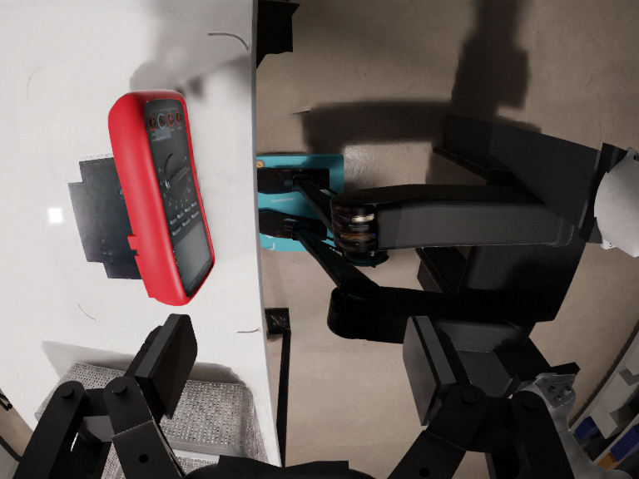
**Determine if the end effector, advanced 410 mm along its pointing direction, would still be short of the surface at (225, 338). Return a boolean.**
False

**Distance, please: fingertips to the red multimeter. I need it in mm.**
180 mm

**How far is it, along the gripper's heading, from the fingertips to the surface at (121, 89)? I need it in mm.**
206 mm

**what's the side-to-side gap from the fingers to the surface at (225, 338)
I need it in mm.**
Left: 114 mm

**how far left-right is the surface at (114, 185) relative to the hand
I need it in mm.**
Left: 220 mm

